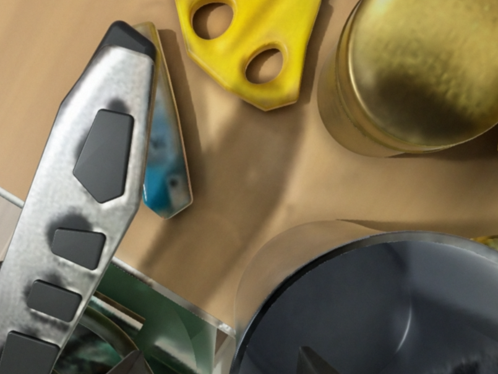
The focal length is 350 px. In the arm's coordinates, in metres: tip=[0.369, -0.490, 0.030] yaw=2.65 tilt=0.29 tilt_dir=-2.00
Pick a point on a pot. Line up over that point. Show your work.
Pot: pixel (57, 219)
Spot straight below the gripper: (224, 294)
Offset right in the image ≈ -0.058 m
Offset up in the image ≈ 0.044 m
Image right, in the arm's axes = (cos(yaw), sin(yaw)) = (cos(2.65), sin(2.65)) = (-0.882, 0.472)
Image up, in the arm's axes = (-sin(yaw), cos(yaw)) = (-0.472, -0.882)
Move = offset right × image right + offset up × image up = -0.058 × (-0.882, 0.472) + 0.044 × (-0.472, -0.882) = (0.030, -0.066) m
Goal = tip + move = (0.369, -0.490) + (0.030, -0.066) = (0.399, -0.556) m
Distance to move = √(0.030² + (-0.066)²) = 0.072 m
Already lined up (within 0.02 m)? 0.072 ≥ 0.02, so no
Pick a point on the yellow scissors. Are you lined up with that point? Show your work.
Yellow scissors: pixel (287, 21)
Spot straight below the gripper: (224, 294)
Offset right in the image ≈ 0.029 m
Offset up in the image ≈ 0.131 m
Image right, in the arm's axes = (cos(yaw), sin(yaw)) = (cos(2.65), sin(2.65)) = (-0.882, 0.472)
Image up, in the arm's axes = (-sin(yaw), cos(yaw)) = (-0.472, -0.882)
Move = offset right × image right + offset up × image up = 0.029 × (-0.882, 0.472) + 0.131 × (-0.472, -0.882) = (-0.087, -0.102) m
Goal = tip + move = (0.369, -0.490) + (-0.087, -0.102) = (0.282, -0.592) m
Distance to move = √((-0.087)² + (-0.102)²) = 0.134 m
Lined up (within 0.02 m)? 0.134 ≥ 0.02, so no
